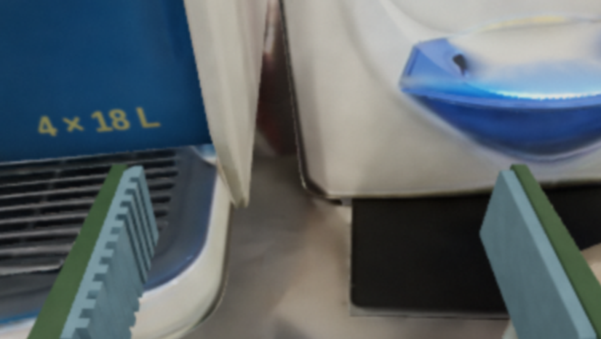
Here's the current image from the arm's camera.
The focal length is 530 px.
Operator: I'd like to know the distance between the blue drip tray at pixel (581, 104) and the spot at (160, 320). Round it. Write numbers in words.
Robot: twenty-four centimetres
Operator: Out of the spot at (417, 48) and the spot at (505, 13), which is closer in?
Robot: the spot at (417, 48)
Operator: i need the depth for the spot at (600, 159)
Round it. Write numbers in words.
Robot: thirty-four centimetres
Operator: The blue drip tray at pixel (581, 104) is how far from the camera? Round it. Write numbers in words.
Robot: twenty-eight centimetres
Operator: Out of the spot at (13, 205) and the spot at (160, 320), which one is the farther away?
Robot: the spot at (13, 205)
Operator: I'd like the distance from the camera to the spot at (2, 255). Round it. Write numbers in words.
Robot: twenty-three centimetres
